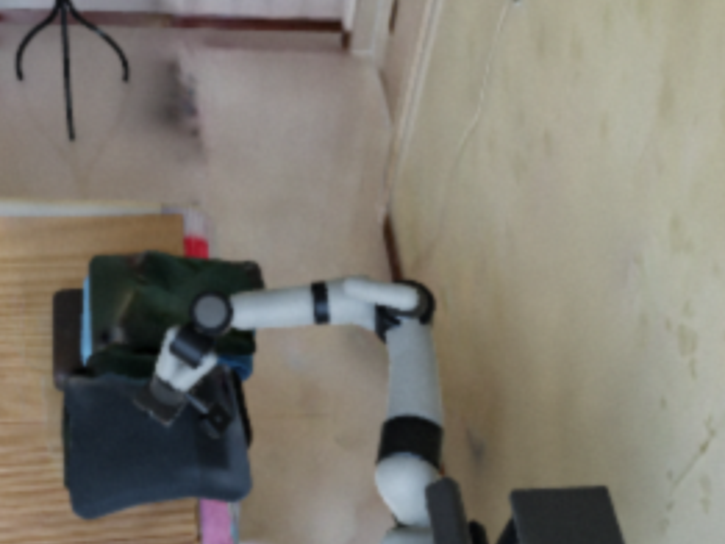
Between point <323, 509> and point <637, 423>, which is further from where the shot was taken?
point <323, 509>
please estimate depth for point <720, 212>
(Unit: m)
1.3
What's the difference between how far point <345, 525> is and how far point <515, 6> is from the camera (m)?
0.4
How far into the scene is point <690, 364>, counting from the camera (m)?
1.4
